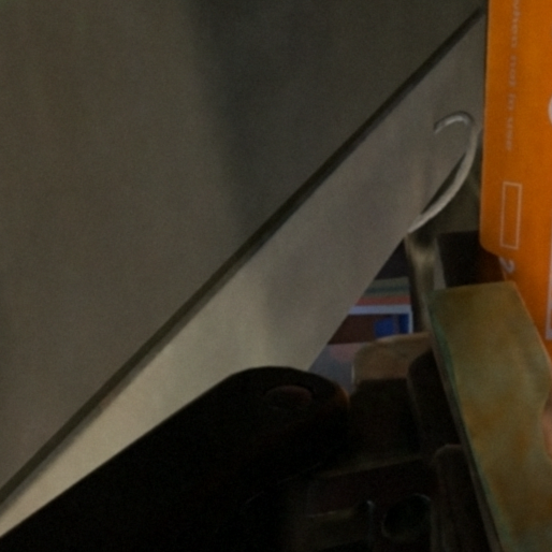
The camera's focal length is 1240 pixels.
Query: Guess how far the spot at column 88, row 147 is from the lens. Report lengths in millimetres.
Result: The camera is 477 millimetres from the spot at column 88, row 147.
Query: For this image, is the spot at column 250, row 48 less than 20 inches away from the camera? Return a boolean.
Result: False
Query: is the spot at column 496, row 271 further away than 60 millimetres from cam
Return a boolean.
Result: True
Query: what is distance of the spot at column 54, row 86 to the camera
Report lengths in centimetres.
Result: Around 45.2 centimetres.
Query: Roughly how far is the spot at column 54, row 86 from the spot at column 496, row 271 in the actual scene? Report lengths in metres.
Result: About 0.326 metres apart.
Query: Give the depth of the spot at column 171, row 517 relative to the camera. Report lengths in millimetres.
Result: The camera is 102 millimetres from the spot at column 171, row 517.
